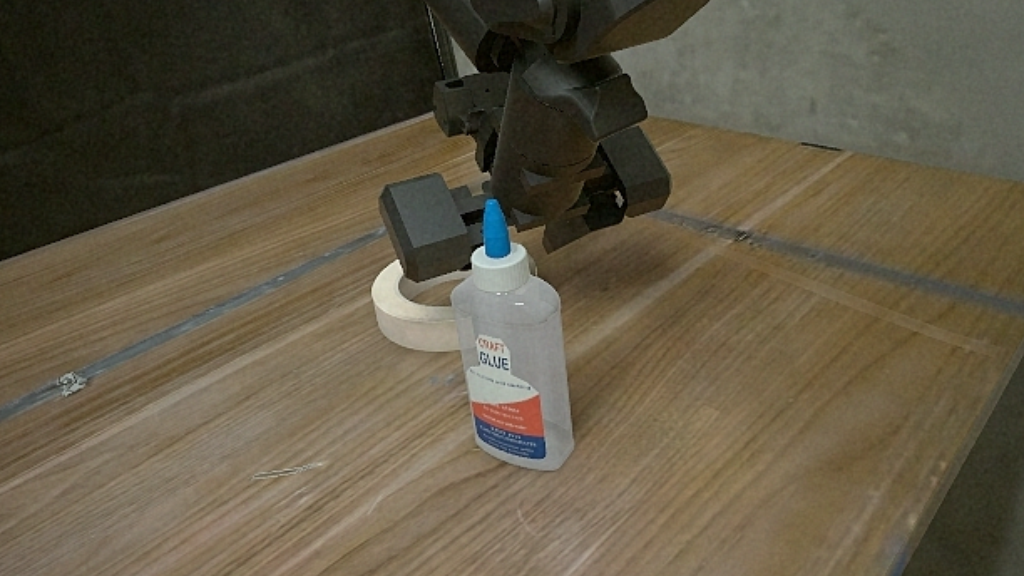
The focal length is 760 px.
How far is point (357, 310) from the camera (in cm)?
55.5
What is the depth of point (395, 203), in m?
0.449
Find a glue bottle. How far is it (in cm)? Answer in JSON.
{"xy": [506, 380], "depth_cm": 37.2}
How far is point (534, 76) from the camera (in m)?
0.378
